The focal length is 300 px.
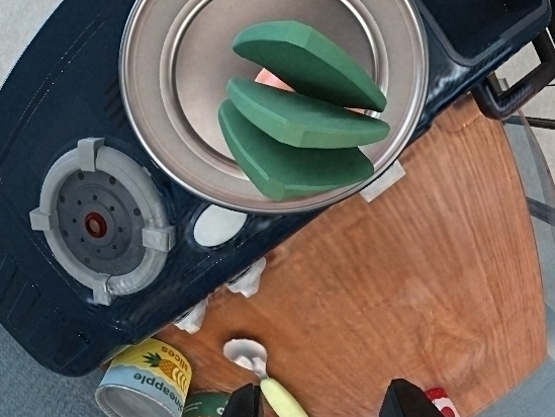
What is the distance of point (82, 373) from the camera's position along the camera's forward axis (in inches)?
6.71

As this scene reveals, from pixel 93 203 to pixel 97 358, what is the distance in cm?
11.7

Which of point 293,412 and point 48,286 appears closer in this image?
point 48,286

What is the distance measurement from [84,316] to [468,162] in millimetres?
268

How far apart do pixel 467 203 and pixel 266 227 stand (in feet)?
0.474

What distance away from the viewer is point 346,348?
0.213 meters

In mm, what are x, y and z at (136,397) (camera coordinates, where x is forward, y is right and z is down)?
(166, -101, 133)

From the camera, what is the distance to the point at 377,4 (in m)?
0.086

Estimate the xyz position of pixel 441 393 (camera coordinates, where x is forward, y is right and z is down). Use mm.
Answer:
(227, 162, 186)

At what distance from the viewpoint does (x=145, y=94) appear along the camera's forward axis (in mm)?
88

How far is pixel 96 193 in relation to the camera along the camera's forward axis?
0.421 ft

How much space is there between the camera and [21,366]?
0.161 m

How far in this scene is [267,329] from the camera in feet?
0.674

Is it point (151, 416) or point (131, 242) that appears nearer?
point (131, 242)

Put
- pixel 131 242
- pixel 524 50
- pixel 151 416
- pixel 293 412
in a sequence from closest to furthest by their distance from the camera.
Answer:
pixel 131 242 < pixel 151 416 < pixel 293 412 < pixel 524 50

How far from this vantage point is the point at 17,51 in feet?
2.310

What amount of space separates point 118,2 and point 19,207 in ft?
0.420
